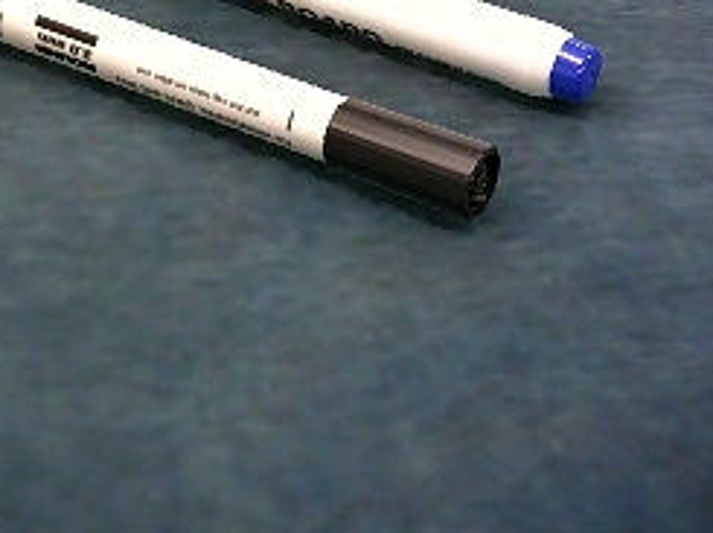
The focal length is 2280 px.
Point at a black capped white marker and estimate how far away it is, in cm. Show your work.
Pixel: (123, 56)
Endpoints: (92, 75), (114, 15)
Size in the image = √((114 − 92)² + (75 − 15)²) = 64 px
True size ≈ 1.4 cm
Distance = focal length × true size / size in the image = 2280 × 1.4 / 64 = 49.9 cm
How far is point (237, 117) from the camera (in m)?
0.47
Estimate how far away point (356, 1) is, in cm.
50.0
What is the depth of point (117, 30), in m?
0.48
